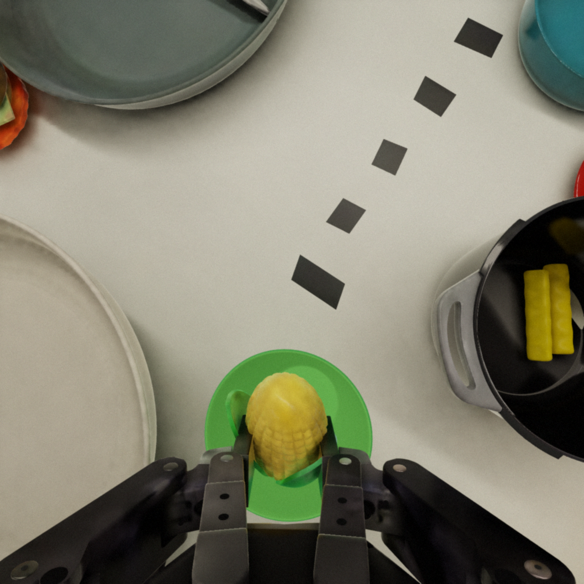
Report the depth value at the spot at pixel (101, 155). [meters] 0.288
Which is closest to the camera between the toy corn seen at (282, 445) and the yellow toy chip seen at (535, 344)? toy corn
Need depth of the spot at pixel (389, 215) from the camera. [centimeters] 25.8
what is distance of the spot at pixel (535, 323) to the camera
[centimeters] 22.8
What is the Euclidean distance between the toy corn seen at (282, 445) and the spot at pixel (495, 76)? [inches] 10.6
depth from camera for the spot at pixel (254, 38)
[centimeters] 24.1
